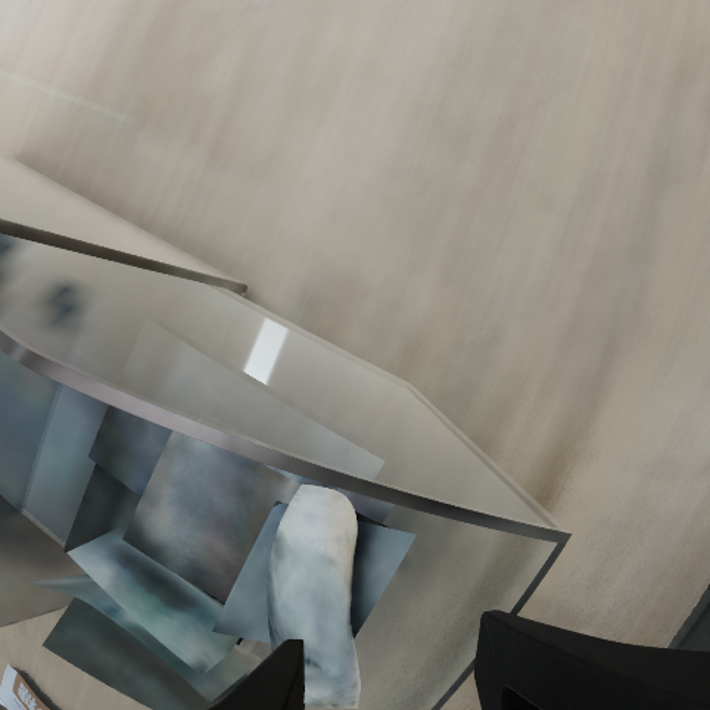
Compared with the fingertips, the packet located at column 324, row 529 sits off to the side by 1 centimeter left.
To line up on the packet located at column 324, row 529, the camera view shows the gripper should go up.
For alignment with pixel column 466, row 165, the direction of travel is right.
In the gripper's forward direction, the gap from the tips to the packet located at column 324, row 529 measures 3 centimeters.
